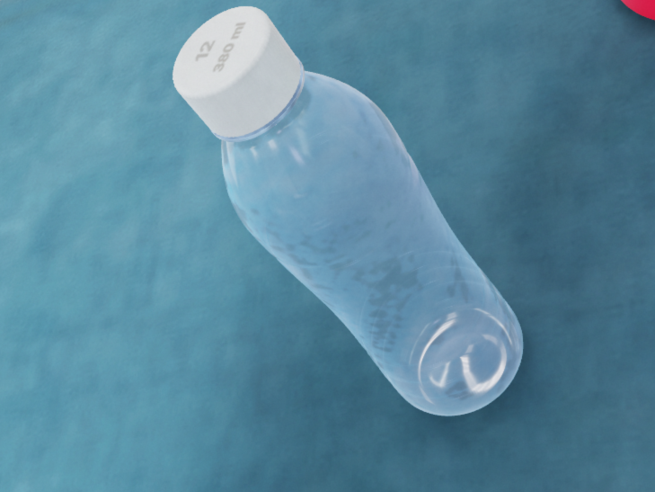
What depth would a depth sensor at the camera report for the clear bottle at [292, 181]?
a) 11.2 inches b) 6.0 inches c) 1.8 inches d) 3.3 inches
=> a) 11.2 inches
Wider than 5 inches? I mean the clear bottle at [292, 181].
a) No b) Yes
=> a) No
